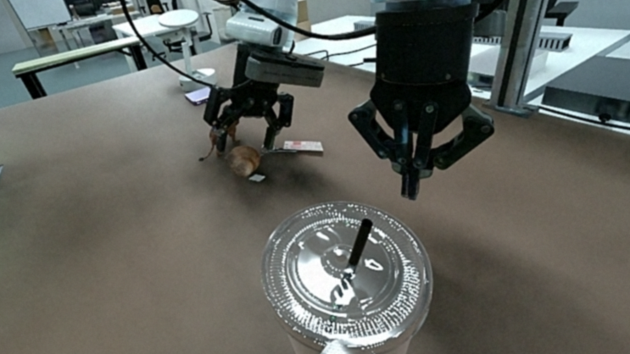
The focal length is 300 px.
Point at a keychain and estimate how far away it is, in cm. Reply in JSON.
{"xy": [241, 159], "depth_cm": 49.4}
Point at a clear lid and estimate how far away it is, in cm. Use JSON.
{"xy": [339, 303], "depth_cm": 16.1}
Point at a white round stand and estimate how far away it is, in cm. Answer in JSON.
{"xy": [180, 19], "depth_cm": 90.0}
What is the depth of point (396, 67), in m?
0.25
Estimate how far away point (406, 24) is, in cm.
22.9
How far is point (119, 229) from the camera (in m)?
0.45
